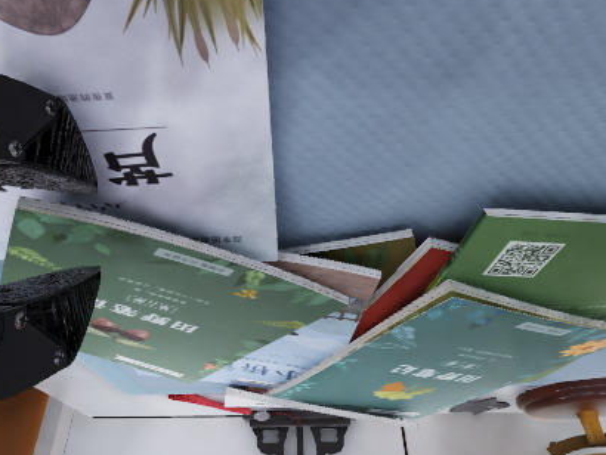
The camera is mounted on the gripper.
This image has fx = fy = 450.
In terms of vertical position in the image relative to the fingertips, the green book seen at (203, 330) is further down.
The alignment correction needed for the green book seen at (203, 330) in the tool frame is 2.9 cm to the right and 6.9 cm down.
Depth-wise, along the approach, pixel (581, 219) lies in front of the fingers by 1.9 cm.
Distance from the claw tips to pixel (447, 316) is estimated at 18.7 cm.
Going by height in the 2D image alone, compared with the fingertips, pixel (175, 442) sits lower.
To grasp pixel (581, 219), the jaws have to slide right.
